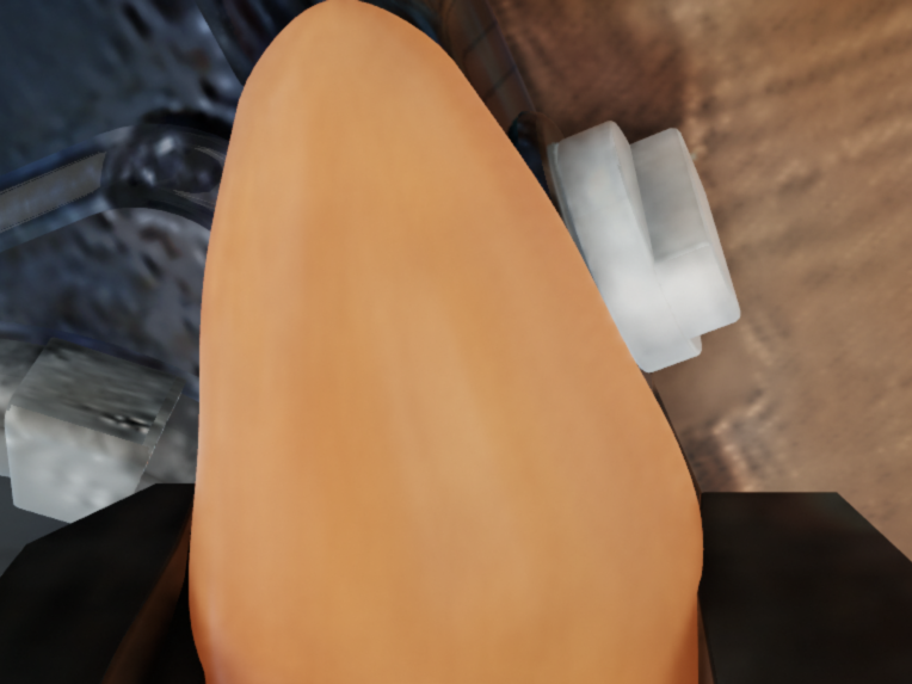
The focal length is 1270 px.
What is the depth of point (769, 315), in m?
0.163
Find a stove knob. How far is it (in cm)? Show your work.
Location: (661, 208)
Edges: (607, 121), (693, 356)
Apparent span = √((693 - 607)² + (356 - 121)²) = 250 px
True span ≈ 2.6 cm
Depth = focal length × true span / apparent span = 1270 × 2.6 / 250 = 13.2 cm
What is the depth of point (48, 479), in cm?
10.9
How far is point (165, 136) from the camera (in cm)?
10.6
